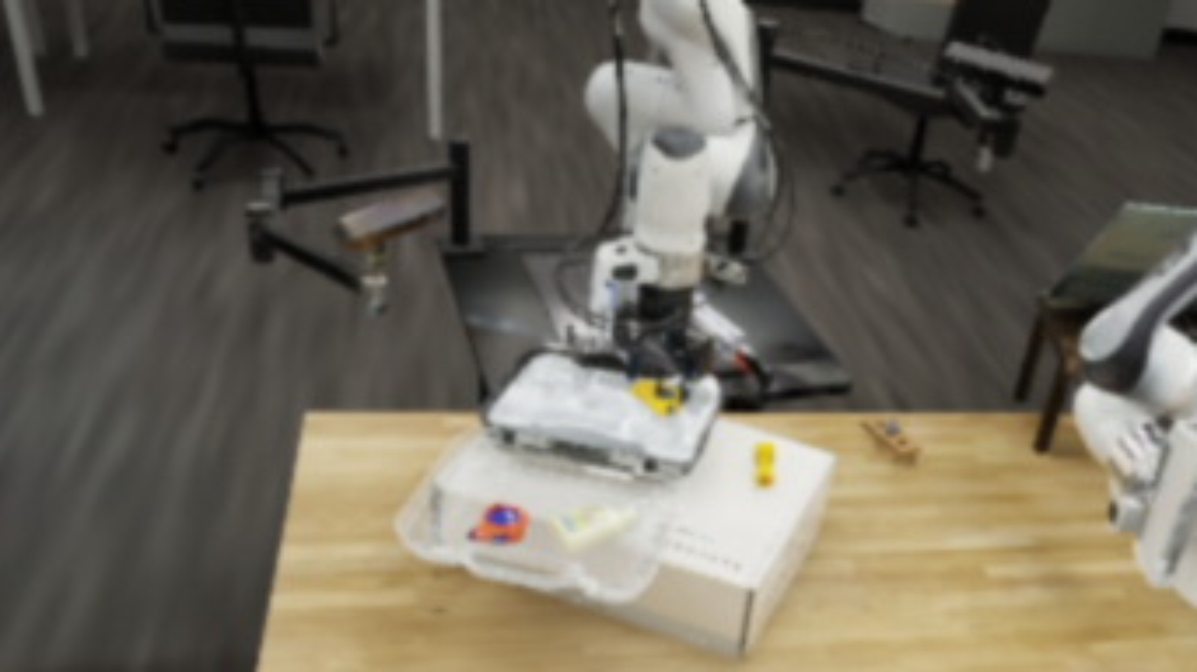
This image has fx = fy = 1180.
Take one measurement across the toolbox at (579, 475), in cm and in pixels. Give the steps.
Real size ≈ 29.0 cm
Edges: (458, 437), (681, 507)
Size in pixels = √((681 - 458)² + (507 - 437)²) = 234 px
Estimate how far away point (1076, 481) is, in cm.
184.8
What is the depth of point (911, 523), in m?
1.692
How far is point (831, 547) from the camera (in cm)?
161.7
